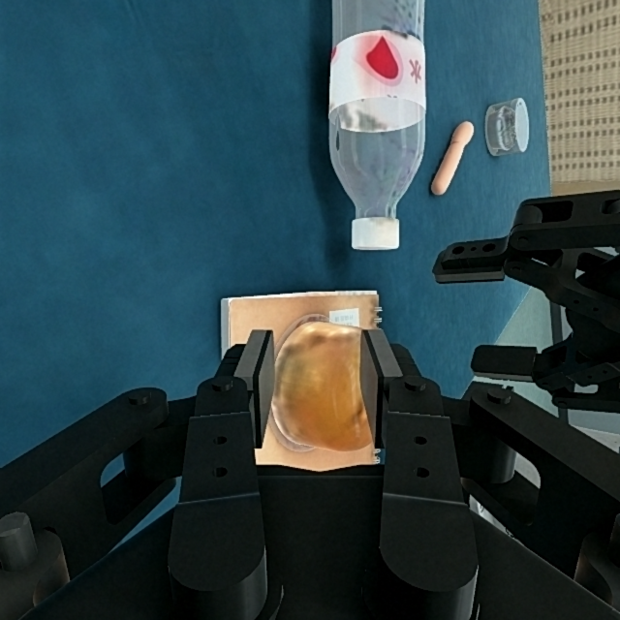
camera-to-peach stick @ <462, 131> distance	47 cm.
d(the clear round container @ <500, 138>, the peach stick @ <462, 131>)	10 cm.
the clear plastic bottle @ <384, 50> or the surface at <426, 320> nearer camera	The clear plastic bottle @ <384, 50>.
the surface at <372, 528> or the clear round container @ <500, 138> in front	The surface at <372, 528>.
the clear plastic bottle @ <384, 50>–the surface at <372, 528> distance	28 cm.
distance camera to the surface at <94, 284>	19 cm.
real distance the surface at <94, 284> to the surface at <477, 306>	46 cm.
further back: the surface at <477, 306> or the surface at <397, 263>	The surface at <477, 306>.
